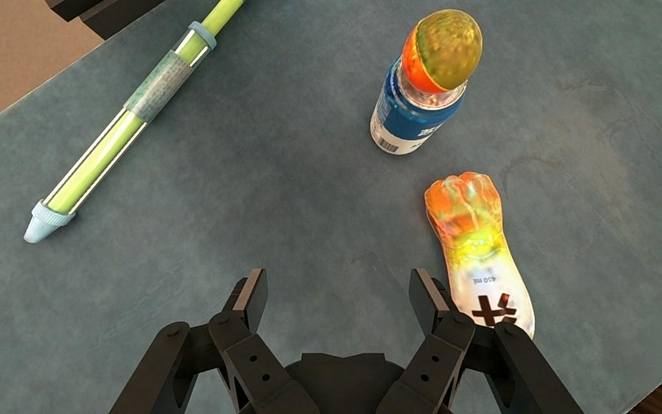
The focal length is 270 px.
Q: Straight-line distance, the point at (322, 273) to the point at (562, 200)? In centimeters, please. Leave out the unit.
A: 28.5
Q: I need the actual distance from the point at (217, 87) to the point at (209, 398), not the on-screen one. In centimeters, please. Leave out the unit.
A: 35.1
Q: Pick the farther one: the point at (523, 150) or the point at (456, 182).
A: point at (523, 150)
Q: Can you measure the point at (523, 150) to the point at (335, 98)? In centimeters, please. Leave out the unit.
A: 22.8
